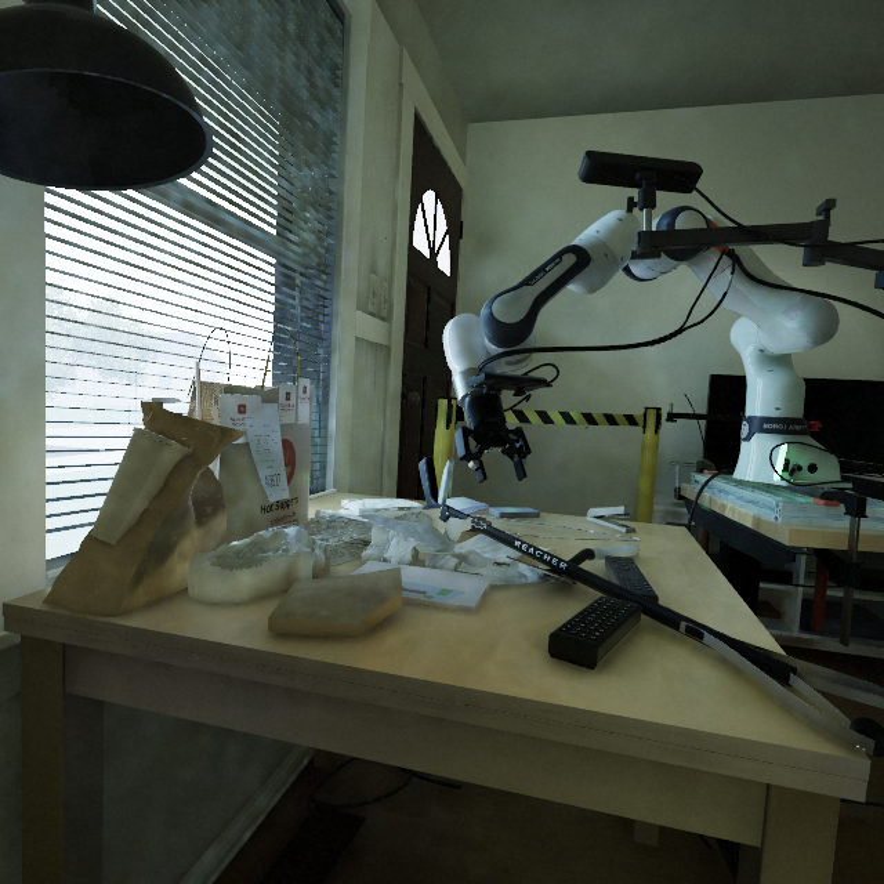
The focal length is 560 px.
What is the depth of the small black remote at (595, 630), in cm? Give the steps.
Actual size ≈ 5.6 cm
Edge pixels: (577, 613), (614, 649)
Size in pixels = √((614 − 577)² + (649 − 613)²) = 52 px
Depth = focal length × actual size ÷ size in pixels = 560 × 5.6 ÷ 52 = 60.3 cm
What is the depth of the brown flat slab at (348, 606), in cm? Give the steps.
Actual size ≈ 15.5 cm
Edge pixels: (268, 617), (401, 599)
Size in pixels = √((401 − 268)² + (617 − 599)²) = 134 px
Depth = focal length × actual size ÷ size in pixels = 560 × 15.5 ÷ 134 = 64.8 cm
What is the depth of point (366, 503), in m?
1.272
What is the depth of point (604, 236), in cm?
110.3
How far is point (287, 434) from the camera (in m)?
1.046
